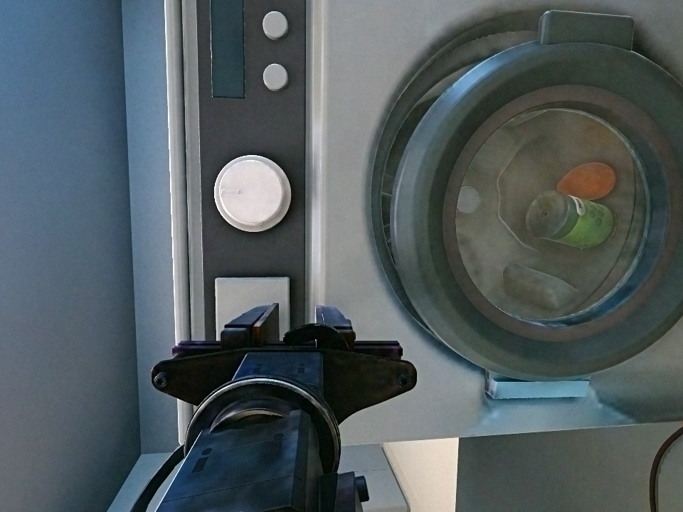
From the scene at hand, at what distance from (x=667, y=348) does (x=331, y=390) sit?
0.295m

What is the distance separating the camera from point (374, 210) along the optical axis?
0.261 metres

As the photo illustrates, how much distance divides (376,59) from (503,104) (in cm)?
8.6

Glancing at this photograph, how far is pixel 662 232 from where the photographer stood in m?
0.254

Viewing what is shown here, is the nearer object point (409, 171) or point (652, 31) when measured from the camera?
point (409, 171)

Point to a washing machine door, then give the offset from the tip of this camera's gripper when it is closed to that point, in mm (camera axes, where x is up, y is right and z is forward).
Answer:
[579,242], offset (48, 193, 59)

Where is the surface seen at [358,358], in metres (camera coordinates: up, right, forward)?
(-0.039, 0.006, 0.132)

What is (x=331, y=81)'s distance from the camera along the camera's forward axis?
21.9 centimetres

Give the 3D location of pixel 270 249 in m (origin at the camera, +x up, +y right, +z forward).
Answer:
(0.005, -0.050, 0.237)

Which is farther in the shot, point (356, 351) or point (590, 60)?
point (590, 60)

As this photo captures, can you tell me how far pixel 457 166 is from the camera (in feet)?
0.745

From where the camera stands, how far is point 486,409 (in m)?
0.261

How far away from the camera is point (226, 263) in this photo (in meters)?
0.232

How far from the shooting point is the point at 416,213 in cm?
21.8

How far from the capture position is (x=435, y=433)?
25.5 cm

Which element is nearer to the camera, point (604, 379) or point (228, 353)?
point (228, 353)

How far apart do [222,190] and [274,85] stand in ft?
0.255

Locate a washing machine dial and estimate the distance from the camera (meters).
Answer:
[257,178], 0.212 meters

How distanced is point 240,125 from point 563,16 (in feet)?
0.691
